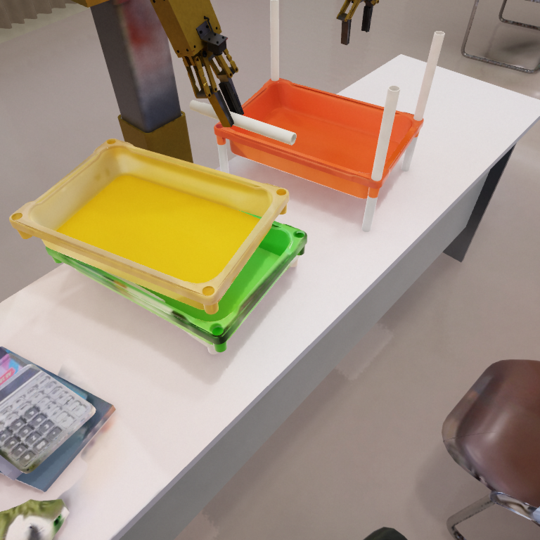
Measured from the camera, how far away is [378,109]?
1.205 meters

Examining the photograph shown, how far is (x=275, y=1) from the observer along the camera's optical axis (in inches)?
44.72

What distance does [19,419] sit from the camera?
2.476 feet

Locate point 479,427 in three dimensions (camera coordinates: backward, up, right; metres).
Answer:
(-1.090, -0.375, 0.498)

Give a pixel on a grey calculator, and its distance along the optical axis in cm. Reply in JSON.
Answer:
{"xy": [51, 411], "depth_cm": 76.3}

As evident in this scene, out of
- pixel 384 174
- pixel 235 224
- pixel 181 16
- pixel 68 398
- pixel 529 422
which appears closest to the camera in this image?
pixel 181 16

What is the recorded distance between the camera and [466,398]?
3.819ft

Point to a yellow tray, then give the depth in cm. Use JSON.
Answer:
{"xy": [201, 249], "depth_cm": 90.0}

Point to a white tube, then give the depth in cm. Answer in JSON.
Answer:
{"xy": [285, 137], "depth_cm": 82.0}

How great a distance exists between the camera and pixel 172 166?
3.210 feet

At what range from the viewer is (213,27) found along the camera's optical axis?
30.19 inches

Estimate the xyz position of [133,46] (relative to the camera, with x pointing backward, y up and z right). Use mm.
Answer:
(-1202, 586, -356)

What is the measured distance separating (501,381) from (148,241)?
93.6cm

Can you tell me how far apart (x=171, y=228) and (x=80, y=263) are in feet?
0.618

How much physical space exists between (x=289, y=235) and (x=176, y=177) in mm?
285

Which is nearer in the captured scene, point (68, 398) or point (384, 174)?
point (68, 398)

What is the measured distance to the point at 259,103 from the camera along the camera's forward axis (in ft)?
4.143

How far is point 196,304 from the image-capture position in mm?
792

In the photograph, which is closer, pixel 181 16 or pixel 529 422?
pixel 181 16

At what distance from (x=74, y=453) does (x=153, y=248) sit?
387 millimetres
